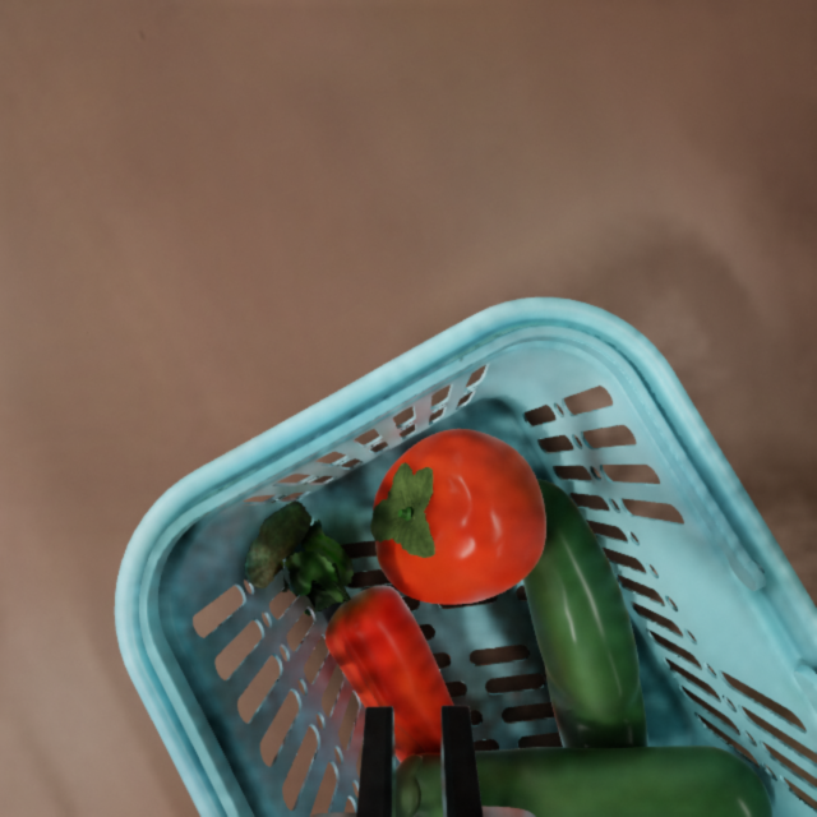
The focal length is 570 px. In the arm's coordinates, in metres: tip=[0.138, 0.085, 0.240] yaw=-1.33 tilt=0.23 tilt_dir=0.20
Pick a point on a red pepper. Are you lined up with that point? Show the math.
Red pepper: pixel (369, 636)
Spot straight below the gripper: (410, 579)
Gap right in the image ≈ -0.020 m
Gap up in the image ≈ -0.018 m
Image right, in the arm's axes = (cos(yaw), sin(yaw)) = (cos(-1.33), sin(-1.33)) = (0.238, -0.971)
Image up, in the arm's axes = (-sin(yaw), cos(yaw)) = (0.971, 0.238)
Move = gap right × image right + gap up × image up = -0.020 × (0.238, -0.971) + (-0.018) × (0.971, 0.238) = (-0.022, 0.015) m
New position = tip + move = (0.138, 0.085) + (-0.022, 0.015) = (0.116, 0.100) m
Distance to move = √((-0.022)² + 0.015²) = 0.027 m
Lined up (within 0.02 m)? 0.027 ≥ 0.02, so no
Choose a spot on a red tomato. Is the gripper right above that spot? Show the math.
Red tomato: pixel (474, 497)
Spot straight below the gripper: (410, 579)
Gap right in the image ≈ 0.026 m
Gap up in the image ≈ 0.053 m
Image right, in the arm's axes = (cos(yaw), sin(yaw)) = (cos(-1.33), sin(-1.33)) = (0.238, -0.971)
Image up, in the arm's axes = (-sin(yaw), cos(yaw)) = (0.971, 0.238)
Move = gap right × image right + gap up × image up = 0.026 × (0.238, -0.971) + 0.053 × (0.971, 0.238) = (0.058, -0.013) m
New position = tip + move = (0.138, 0.085) + (0.058, -0.013) = (0.196, 0.072) m
Distance to move = √(0.058² + (-0.013)²) = 0.059 m
Lined up (within 0.02 m)? 0.059 ≥ 0.02, so no
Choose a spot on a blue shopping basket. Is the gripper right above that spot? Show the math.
Blue shopping basket: pixel (212, 741)
Spot straight below the gripper: (410, 579)
Gap right in the image ≈ -0.064 m
Gap up in the image ≈ -0.019 m
Image right, in the arm's axes = (cos(yaw), sin(yaw)) = (cos(-1.33), sin(-1.33)) = (0.238, -0.971)
Image up, in the arm's axes = (-sin(yaw), cos(yaw)) = (0.971, 0.238)
Move = gap right × image right + gap up × image up = -0.064 × (0.238, -0.971) + (-0.019) × (0.971, 0.238) = (-0.034, 0.058) m
New position = tip + move = (0.138, 0.085) + (-0.034, 0.058) = (0.104, 0.143) m
Distance to move = √((-0.034)² + 0.058²) = 0.067 m
Lined up (within 0.02 m)? 0.067 ≥ 0.02, so no
